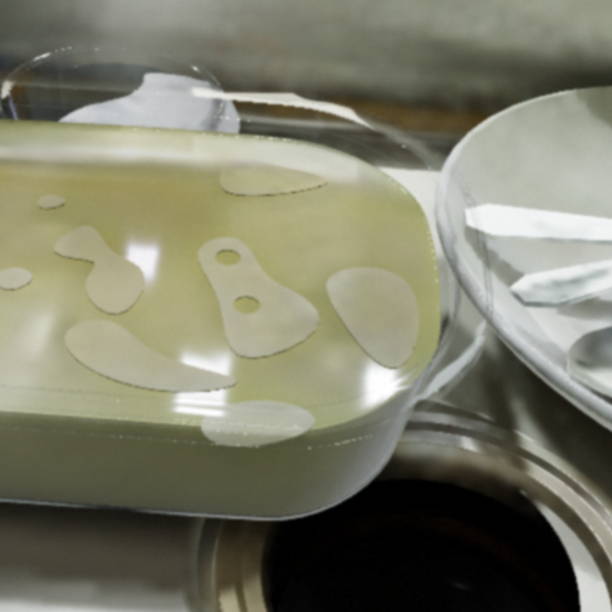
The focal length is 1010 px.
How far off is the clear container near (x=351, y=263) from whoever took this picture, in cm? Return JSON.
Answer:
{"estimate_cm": 27.9}
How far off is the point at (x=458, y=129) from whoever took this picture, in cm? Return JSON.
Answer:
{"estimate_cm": 42.3}
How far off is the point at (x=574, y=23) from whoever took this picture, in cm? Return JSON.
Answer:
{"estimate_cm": 40.7}
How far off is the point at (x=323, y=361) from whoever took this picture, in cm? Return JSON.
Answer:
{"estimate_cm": 24.7}
